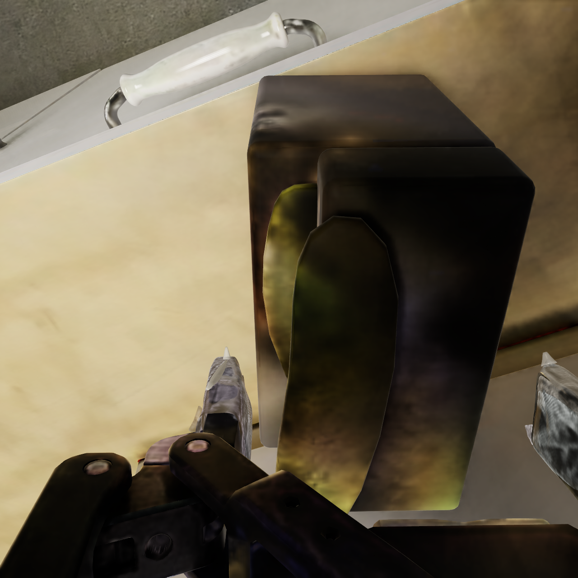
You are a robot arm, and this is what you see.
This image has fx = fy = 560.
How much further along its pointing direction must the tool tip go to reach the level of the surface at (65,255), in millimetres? 126 millimetres
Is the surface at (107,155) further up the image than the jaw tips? Yes
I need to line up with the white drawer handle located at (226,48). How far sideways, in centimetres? Left 5.9 centimetres
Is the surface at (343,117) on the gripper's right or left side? Left
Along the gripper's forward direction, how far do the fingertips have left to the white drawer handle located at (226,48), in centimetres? 17.6 centimetres
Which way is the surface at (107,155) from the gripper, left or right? Left
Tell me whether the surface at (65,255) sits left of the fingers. Yes
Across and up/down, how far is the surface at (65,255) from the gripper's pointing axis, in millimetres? Left 140 millimetres, then up 16 millimetres
